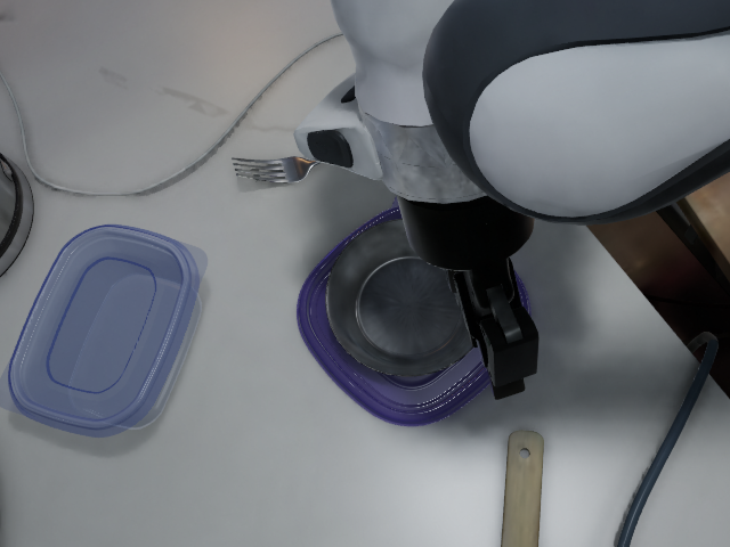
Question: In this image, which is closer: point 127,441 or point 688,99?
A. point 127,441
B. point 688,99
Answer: B

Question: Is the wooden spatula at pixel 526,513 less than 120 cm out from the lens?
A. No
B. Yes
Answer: B

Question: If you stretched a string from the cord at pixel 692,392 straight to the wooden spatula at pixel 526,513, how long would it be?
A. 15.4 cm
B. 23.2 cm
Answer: A

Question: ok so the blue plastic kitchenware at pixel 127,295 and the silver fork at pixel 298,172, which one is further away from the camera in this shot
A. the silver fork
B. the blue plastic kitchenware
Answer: A

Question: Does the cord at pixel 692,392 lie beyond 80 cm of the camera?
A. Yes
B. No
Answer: B

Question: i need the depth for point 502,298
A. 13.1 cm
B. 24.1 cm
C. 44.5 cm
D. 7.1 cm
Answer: C

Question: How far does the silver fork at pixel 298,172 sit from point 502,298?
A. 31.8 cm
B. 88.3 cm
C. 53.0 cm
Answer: A

